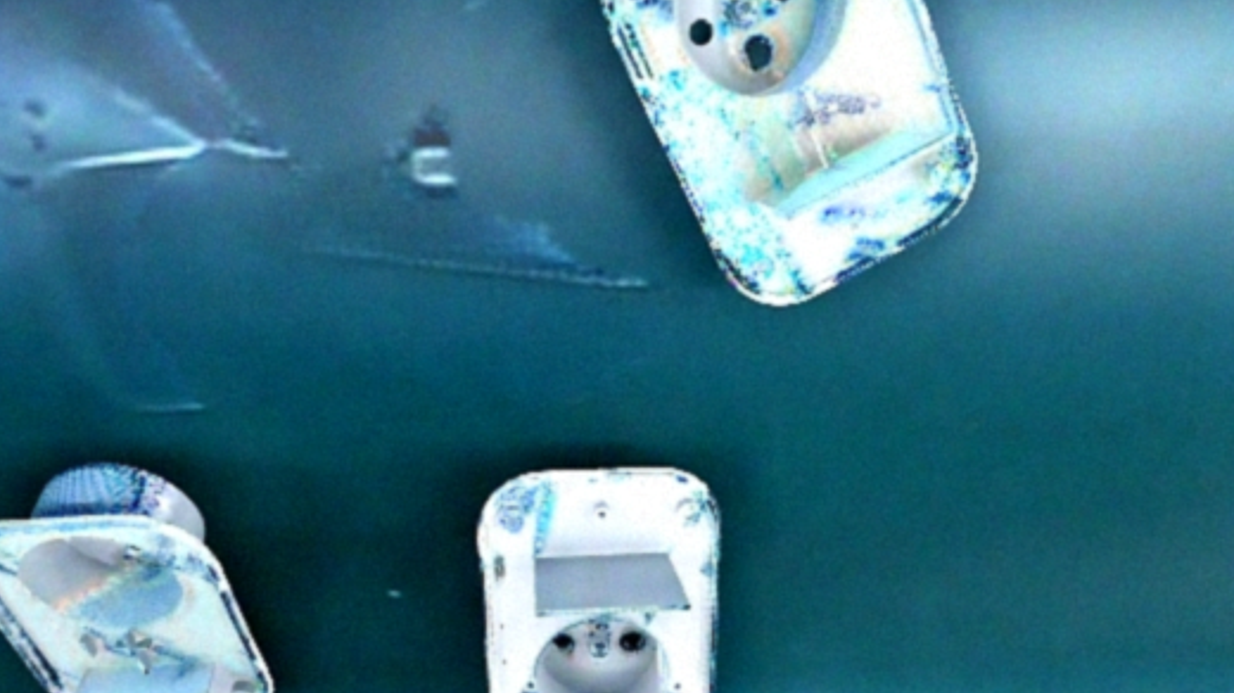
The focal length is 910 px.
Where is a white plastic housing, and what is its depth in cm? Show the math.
Position in the image: (630, 580)
Opposite edges: (484, 620), (718, 610)
Size in the image = sqrt((718 - 484)^2 + (620 - 610)^2) = 234 px
Physical size ≈ 5.7 cm
Distance = focal length * physical size / size in the image = 910 * 5.7 / 234 = 22.2 cm
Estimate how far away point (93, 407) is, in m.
0.214
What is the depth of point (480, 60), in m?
0.193
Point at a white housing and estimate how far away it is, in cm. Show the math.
Position in the image: (883, 131)
Opposite edges: (672, 162), (937, 39)
Size in the image = sqrt((937 - 672)^2 + (162 - 39)^2) = 292 px
Physical size ≈ 5.6 cm
Distance = focal length * physical size / size in the image = 910 * 5.6 / 292 = 17.5 cm
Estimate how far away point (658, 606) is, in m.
0.191
